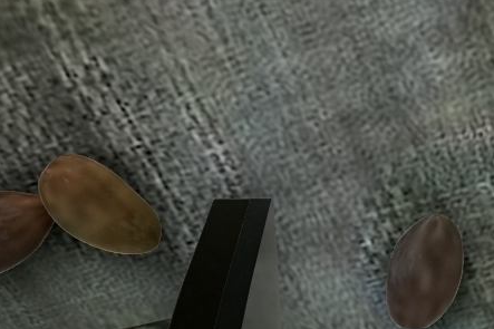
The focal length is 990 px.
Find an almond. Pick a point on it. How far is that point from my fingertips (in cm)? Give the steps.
Where the fingertips would meet: at (393, 267), depth: about 12.9 cm
Almond: at (416, 259), depth: about 13.7 cm
Forward = object depth - fingertip depth = 13.7 - 12.9 = 0.8 cm
Right of the fingertips: about 0.3 cm
Down from the fingertips: about -0.1 cm
Straight-line distance = sqrt(forward^2 + right^2 + down^2) = sqrt(0.8^2 + 0.3^2 + (-0.1)^2) = 0.9 cm
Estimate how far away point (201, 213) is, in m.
0.14
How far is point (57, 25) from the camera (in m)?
0.13
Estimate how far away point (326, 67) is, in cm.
13.1
